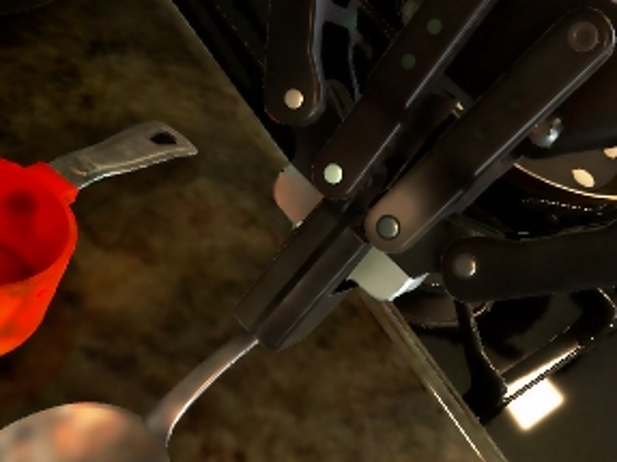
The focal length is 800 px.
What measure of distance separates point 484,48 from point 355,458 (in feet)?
0.479

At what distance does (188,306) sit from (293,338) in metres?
0.083

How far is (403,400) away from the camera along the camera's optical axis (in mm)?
271

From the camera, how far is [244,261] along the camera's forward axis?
28.6 centimetres

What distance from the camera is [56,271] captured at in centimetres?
22.6

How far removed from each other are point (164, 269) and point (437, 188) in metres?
0.134

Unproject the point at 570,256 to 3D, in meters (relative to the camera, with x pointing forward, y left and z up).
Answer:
(0.158, -0.053, -0.005)

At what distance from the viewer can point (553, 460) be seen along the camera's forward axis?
45.7cm

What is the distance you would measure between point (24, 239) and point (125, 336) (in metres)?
0.043

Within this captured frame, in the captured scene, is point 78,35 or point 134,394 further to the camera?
point 78,35

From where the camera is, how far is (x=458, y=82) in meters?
0.167

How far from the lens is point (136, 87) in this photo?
31.7cm

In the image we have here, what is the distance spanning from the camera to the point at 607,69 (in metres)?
0.154

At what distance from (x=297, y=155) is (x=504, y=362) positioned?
34.0 cm

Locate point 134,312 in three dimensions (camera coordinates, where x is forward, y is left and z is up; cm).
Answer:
(26.6, 5.5, -2.6)

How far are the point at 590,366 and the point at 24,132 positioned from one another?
0.370 meters

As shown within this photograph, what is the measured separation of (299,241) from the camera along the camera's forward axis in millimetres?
185

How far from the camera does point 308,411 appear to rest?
0.261 m

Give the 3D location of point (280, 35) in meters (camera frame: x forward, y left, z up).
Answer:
(0.180, 0.006, 0.044)
